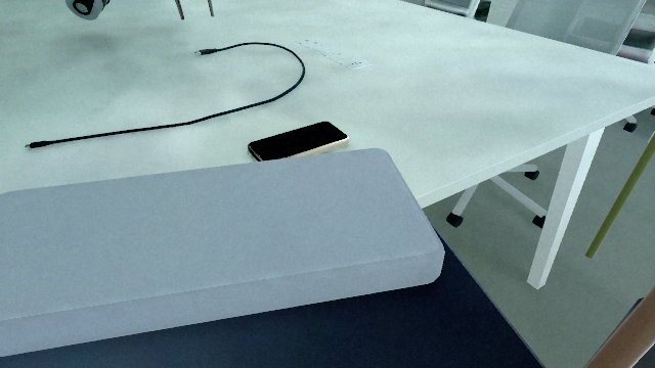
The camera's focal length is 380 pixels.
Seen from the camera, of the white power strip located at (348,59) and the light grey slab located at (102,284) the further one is the white power strip.
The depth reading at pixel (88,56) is ninety-six centimetres.
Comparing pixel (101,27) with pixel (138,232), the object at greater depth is pixel (101,27).
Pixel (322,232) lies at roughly twenty-three centimetres from the camera.
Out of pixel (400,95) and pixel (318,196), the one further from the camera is pixel (400,95).
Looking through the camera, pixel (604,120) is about sixty-nine centimetres away.
